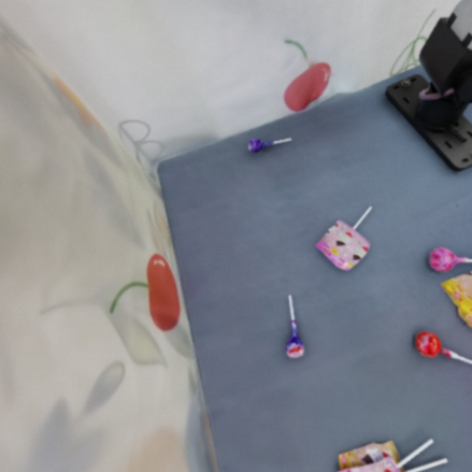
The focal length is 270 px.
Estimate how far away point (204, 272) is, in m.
0.416
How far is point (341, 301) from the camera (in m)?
0.370
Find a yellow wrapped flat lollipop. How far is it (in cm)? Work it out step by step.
Position in the image: (386, 451)
Edge pixels: (339, 458), (397, 452)
Apparent span = √((397 − 339)² + (458 − 452)²) = 58 px
True span ≈ 6.3 cm
Distance = focal length × true span / apparent span = 270 × 6.3 / 58 = 29.3 cm
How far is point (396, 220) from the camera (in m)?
0.404
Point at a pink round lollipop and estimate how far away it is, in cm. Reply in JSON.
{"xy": [449, 260], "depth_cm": 34.3}
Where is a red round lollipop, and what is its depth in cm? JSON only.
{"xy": [424, 339], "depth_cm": 31.7}
